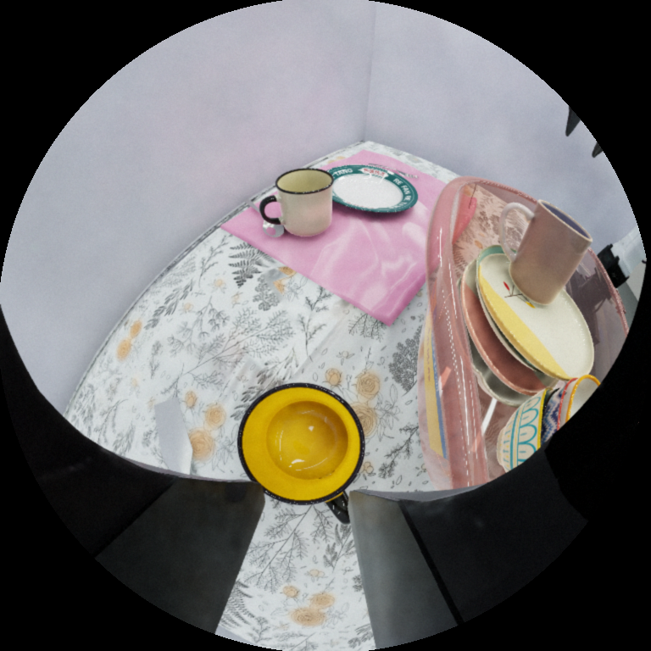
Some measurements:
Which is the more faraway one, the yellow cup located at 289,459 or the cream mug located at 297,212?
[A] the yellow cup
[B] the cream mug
[B] the cream mug
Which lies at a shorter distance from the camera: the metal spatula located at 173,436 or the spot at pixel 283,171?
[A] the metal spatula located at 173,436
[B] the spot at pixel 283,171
[A] the metal spatula located at 173,436
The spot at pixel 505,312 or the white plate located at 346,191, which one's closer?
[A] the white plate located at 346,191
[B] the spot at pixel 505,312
[B] the spot at pixel 505,312
